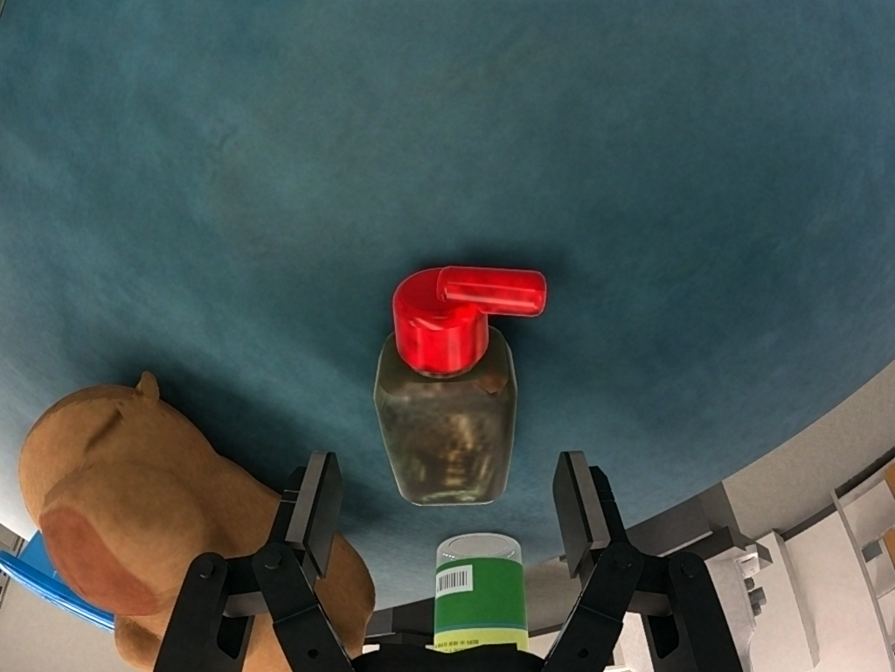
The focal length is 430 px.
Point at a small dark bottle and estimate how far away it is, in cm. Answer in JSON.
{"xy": [449, 408], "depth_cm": 12.7}
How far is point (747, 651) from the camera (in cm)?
25.9
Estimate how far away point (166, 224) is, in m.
0.12
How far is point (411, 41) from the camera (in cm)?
8.9
